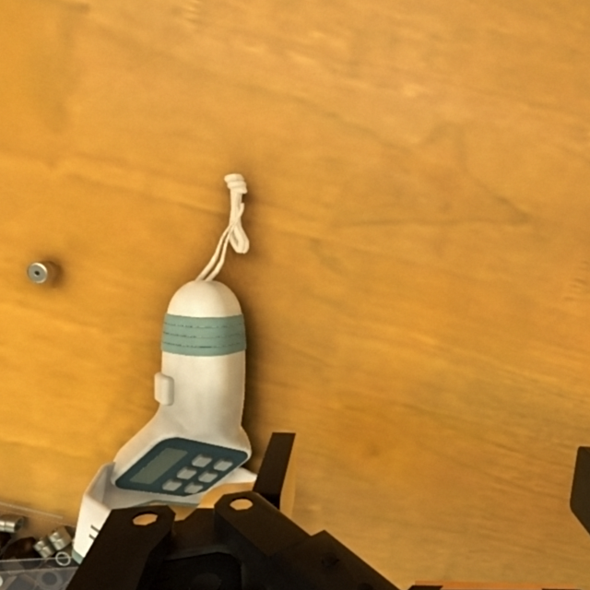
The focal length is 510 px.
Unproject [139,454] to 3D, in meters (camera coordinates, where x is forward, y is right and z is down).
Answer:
(0.245, -0.072, 0.076)

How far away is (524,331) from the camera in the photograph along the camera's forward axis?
0.262 m

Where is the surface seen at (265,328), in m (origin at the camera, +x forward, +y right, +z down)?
(0.276, -0.015, 0.019)

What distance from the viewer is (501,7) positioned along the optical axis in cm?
24.0

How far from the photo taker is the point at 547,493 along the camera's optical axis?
10.84 inches

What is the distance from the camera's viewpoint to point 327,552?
83 millimetres

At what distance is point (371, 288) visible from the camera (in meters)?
0.267

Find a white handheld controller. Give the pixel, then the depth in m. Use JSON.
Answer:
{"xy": [209, 387], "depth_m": 0.241}

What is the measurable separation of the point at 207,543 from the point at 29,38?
25.8 cm

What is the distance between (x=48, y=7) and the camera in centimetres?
26.2

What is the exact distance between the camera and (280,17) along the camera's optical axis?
0.824ft

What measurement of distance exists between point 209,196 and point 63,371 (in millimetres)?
125

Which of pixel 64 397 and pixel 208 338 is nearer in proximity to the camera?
pixel 208 338

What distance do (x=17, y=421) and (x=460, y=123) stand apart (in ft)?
0.939

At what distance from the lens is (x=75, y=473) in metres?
0.300

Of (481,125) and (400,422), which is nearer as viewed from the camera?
(481,125)

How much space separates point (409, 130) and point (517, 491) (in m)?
0.209

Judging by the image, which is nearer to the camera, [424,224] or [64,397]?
[424,224]
